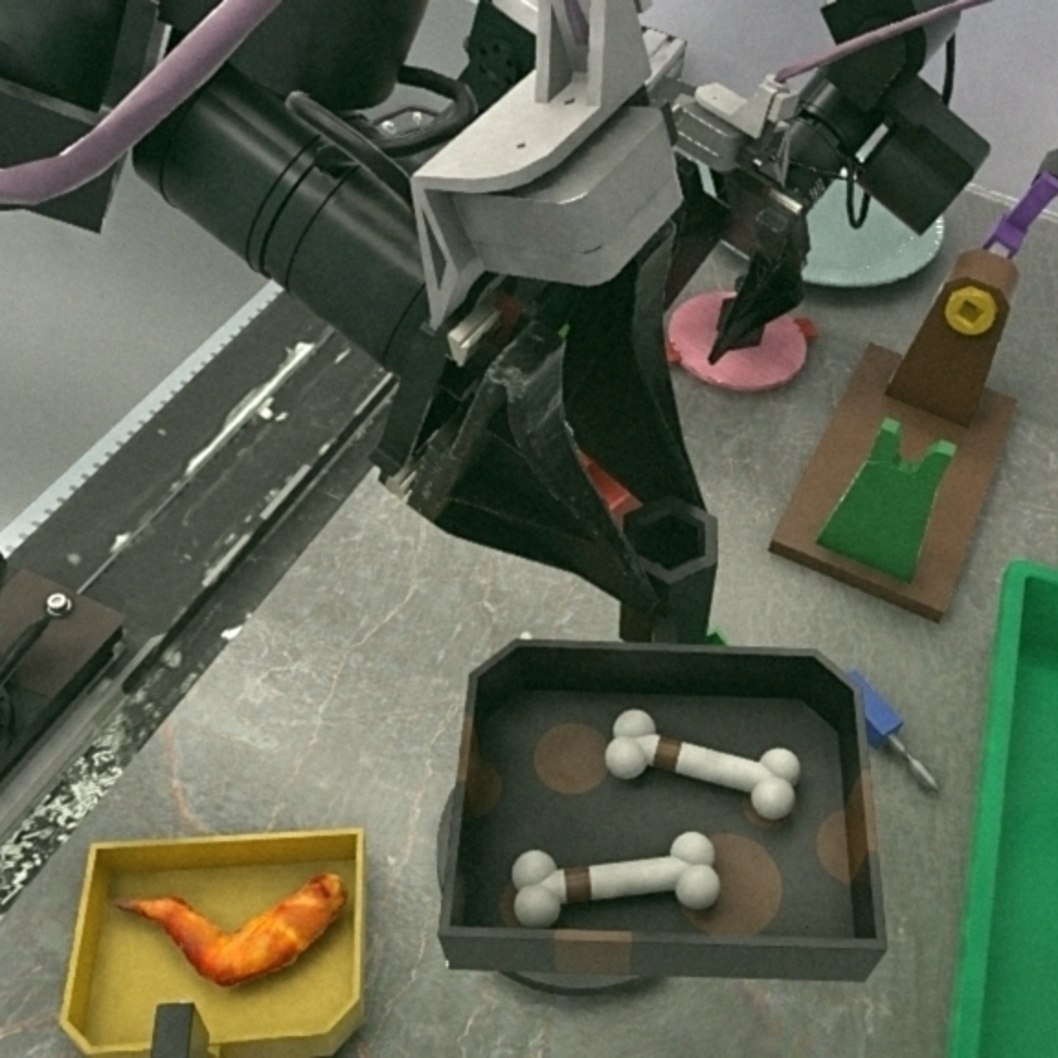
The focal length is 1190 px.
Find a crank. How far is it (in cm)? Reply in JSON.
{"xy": [1046, 184], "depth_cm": 82.7}
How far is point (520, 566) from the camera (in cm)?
75.4
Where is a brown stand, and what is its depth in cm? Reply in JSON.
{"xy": [911, 416], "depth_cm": 87.0}
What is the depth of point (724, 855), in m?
0.384
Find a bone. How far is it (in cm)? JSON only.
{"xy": [687, 882], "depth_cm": 36.6}
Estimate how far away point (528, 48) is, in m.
0.862
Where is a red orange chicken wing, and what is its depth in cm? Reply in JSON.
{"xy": [267, 954], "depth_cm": 56.1}
